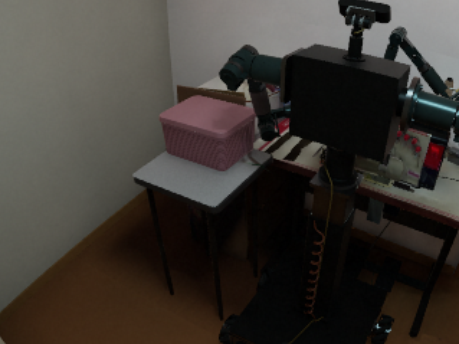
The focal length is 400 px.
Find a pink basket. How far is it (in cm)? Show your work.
Location: (189, 147)
Opposite edges: (165, 148), (253, 144)
Size in pixels = √((253 - 165)² + (148 - 144)²) = 88 px
Actual size ≈ 39.2 cm
Distance from the camera = focal length × actual size / size in pixels = 400 × 39.2 / 88 = 178.2 cm
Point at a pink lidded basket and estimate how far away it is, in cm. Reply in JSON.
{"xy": [196, 110], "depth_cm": 166.6}
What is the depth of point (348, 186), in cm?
131.1
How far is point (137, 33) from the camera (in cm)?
211.9
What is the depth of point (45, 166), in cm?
188.4
